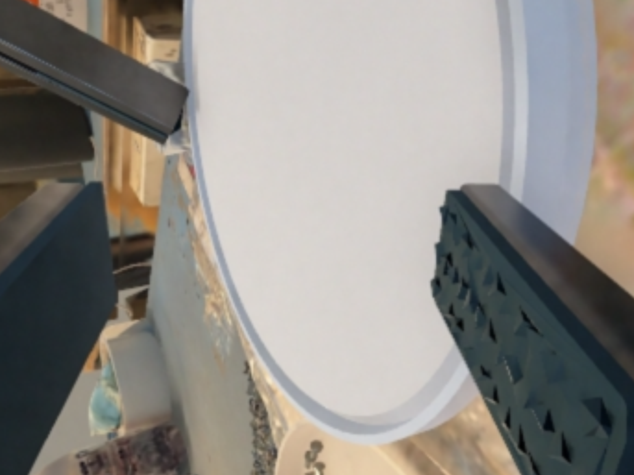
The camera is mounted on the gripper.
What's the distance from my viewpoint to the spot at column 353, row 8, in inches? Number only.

5.2

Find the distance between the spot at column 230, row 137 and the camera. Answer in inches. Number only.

8.3

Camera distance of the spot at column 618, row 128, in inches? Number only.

4.7

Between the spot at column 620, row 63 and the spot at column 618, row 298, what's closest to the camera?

spot at column 618, row 298

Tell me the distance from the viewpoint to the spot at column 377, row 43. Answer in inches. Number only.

5.0

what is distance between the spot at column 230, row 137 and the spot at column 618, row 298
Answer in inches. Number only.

6.6

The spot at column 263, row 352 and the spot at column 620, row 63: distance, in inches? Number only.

5.6

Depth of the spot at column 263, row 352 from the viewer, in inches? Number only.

8.5

